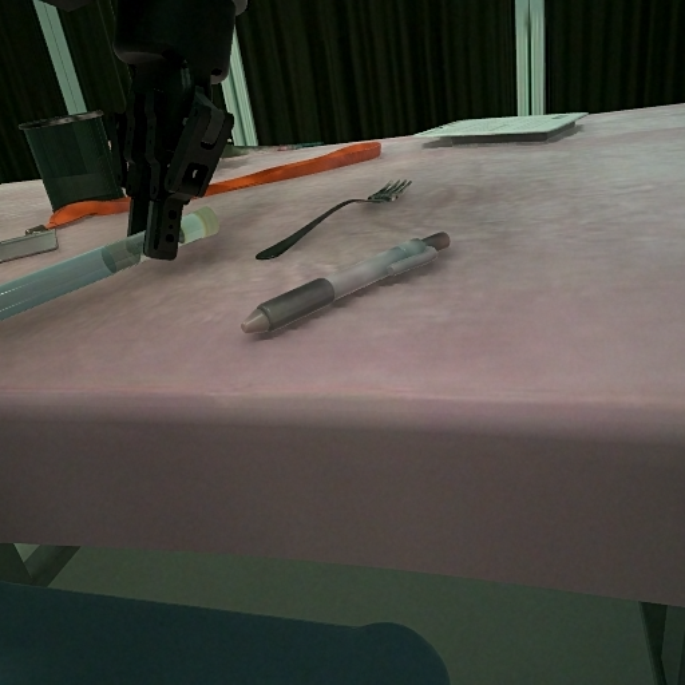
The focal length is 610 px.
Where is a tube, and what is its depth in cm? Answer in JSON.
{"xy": [121, 260], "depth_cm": 40.1}
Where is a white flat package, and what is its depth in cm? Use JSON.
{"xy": [530, 125], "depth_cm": 68.3}
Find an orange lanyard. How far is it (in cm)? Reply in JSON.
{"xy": [66, 214], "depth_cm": 65.1}
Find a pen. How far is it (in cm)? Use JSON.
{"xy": [289, 304], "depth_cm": 30.3}
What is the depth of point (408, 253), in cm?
34.9
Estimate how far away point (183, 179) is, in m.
0.387
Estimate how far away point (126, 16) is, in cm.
37.4
